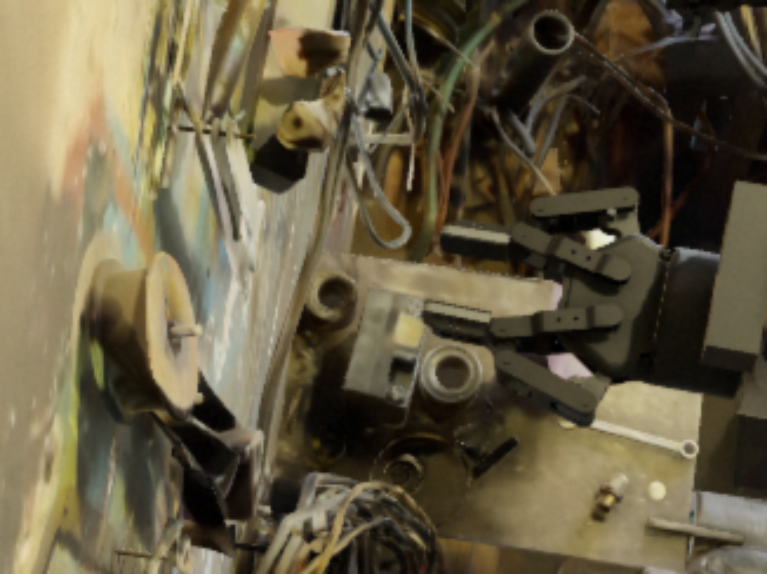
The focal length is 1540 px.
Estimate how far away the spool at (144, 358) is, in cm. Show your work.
Actual size ≈ 6.3 cm
Edges: (136, 268), (149, 411)
Apparent size = √((149 - 136)² + (411 - 268)²) = 144 px
Distance = focal length · actual size / apparent size = 1540 · 6.3 / 144 = 67.4 cm
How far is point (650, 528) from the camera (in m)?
1.59
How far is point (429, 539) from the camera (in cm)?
157.4
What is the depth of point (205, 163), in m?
0.79
